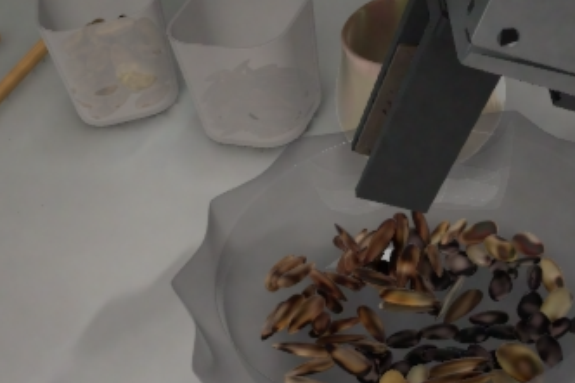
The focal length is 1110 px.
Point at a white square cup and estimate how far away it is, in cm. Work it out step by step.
Location: (215, 32)
Edges: (180, 67), (316, 54)
Size in the image = sqrt((316 - 180)^2 + (67 - 54)^2) = 137 px
Real size: about 6.8 cm
Depth = focal length * real size / size in the image = 1110 * 6.8 / 137 = 55.1 cm
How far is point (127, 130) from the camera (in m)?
0.59
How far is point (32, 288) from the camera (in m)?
0.52
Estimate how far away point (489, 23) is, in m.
0.26
